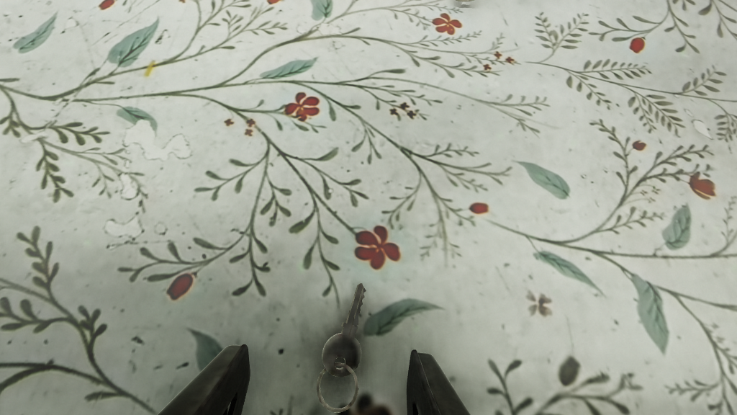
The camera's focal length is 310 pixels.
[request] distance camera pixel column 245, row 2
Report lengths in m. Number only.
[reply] 0.162
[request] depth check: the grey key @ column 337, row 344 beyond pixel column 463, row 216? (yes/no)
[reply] no
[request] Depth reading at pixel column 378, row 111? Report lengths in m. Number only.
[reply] 0.148
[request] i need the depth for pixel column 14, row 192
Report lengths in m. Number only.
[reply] 0.129
